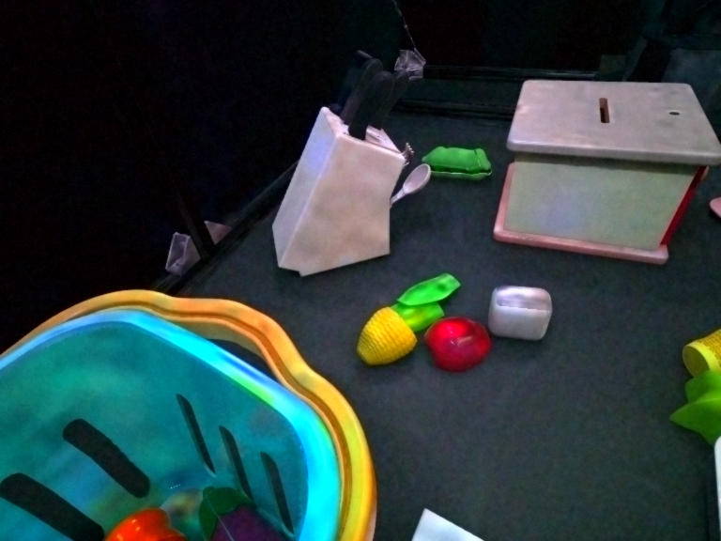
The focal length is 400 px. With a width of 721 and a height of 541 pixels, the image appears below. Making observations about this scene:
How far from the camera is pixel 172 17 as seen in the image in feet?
1.11

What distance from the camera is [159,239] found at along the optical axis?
37.7 cm

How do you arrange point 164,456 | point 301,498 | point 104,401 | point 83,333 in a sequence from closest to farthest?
point 301,498 → point 83,333 → point 104,401 → point 164,456

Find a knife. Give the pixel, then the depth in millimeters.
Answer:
(385, 82), 294 millimeters

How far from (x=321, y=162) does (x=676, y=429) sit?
31.0cm

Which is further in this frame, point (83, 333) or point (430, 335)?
point (430, 335)

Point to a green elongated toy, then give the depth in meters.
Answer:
(463, 156), 0.481 meters

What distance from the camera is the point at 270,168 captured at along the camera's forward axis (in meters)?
0.51

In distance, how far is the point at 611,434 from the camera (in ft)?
0.85

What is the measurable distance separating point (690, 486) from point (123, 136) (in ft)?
1.50

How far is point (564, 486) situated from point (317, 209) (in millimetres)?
264

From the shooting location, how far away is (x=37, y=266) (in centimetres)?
28.9

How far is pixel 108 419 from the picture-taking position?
0.22m

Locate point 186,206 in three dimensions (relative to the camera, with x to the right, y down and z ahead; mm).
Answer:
(-163, -60, 377)

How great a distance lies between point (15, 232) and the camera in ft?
0.89

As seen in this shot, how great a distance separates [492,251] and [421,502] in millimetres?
243

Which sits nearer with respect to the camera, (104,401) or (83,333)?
(83,333)

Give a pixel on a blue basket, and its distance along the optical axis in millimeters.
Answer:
(129, 353), 208 millimeters

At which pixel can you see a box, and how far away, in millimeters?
(628, 164), 323 millimeters

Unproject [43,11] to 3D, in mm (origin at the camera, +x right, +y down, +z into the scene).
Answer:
(-203, -166, 259)

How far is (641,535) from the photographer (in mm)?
219
